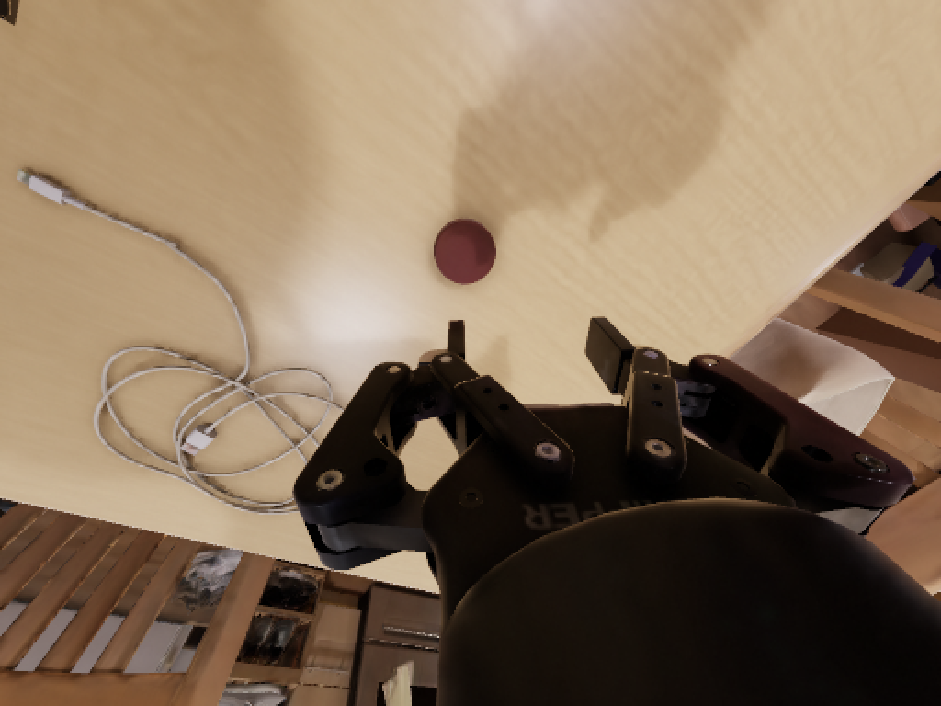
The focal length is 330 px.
the white charging cable at [52, 190] separation from fingertips (centimetres): 26.3
distance from camera to the spot at pixel [320, 238] (centimetres): 20.5
forward fingertip travel left to the dark maroon bottle cap at [467, 258] (centimetres): 5.9
the dark maroon bottle cap at [467, 258] side relative to gripper (left/right): left
